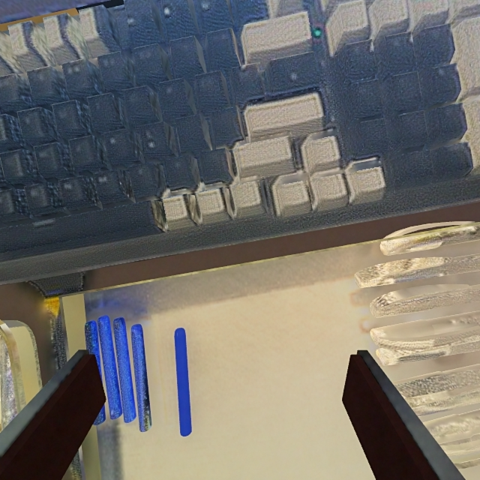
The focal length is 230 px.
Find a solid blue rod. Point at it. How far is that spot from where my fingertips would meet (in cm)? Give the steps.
Where the fingertips would meet: at (223, 377), depth ~ 8.6 cm
Solid blue rod: at (184, 394), depth ~ 12.5 cm
Ahead = object depth - fingertip depth = 12.5 - 8.6 = 3.9 cm
Right of the fingertips ~ -2.4 cm
Down from the fingertips ~ 3.3 cm
Total distance = sqrt(ahead**2 + right**2 + down**2) = sqrt(3.9**2 + (-2.4)**2 + 3.3**2) = 5.6 cm
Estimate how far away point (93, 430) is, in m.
0.13
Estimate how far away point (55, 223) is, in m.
0.12
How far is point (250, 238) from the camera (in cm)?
12.7
